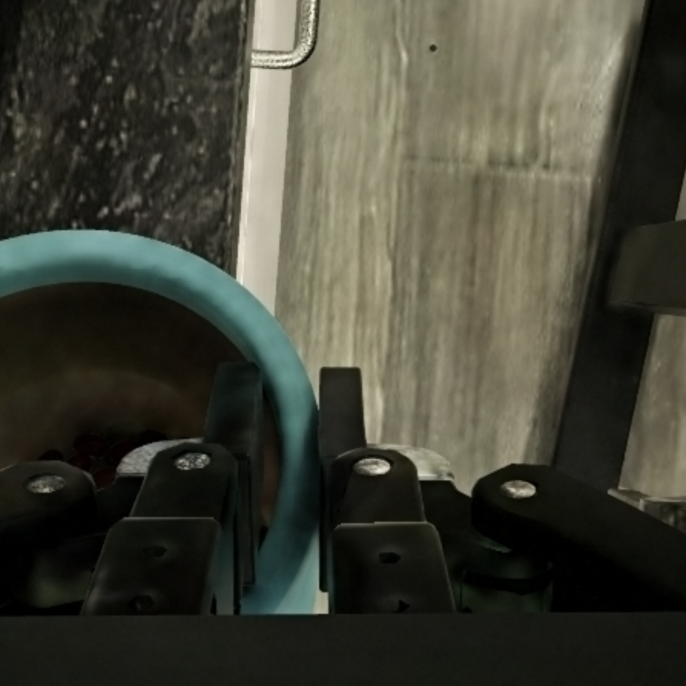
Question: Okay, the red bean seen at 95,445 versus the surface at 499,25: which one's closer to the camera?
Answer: The red bean seen at 95,445 is closer.

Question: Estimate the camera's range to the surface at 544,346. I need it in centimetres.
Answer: It's about 121.1 cm away.

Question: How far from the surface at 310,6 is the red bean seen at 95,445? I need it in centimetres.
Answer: 26.7 cm or so.

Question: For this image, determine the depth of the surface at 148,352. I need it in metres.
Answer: Roughly 0.218 m.

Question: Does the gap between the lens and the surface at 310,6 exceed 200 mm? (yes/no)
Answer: yes

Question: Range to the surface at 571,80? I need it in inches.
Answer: About 47.1 in.

